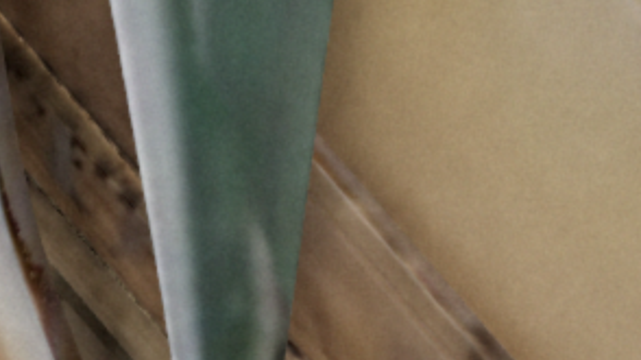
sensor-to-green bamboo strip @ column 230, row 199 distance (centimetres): 6.8
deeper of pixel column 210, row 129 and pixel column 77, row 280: pixel column 77, row 280
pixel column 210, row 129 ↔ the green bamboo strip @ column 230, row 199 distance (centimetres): 1.1
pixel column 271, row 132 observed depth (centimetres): 6.3
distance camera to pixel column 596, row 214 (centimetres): 6.8
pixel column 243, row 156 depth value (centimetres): 6.4
